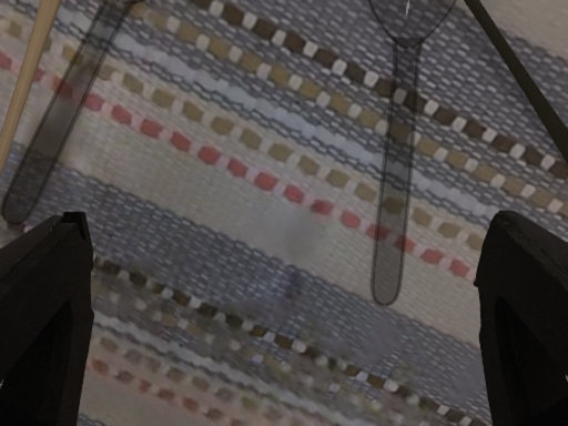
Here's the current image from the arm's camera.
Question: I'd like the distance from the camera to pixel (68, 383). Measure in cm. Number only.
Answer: 9.7

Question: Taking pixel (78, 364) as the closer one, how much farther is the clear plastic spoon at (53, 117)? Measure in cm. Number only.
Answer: 17.8

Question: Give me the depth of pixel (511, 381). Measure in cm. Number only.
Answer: 9.6

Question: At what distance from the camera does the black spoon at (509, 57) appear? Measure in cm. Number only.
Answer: 25.1

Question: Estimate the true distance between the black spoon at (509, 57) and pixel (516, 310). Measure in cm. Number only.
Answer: 18.3

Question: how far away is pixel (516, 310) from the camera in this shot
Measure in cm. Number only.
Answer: 9.1

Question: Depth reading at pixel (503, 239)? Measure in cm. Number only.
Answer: 9.6

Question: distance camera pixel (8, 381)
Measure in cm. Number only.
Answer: 9.5

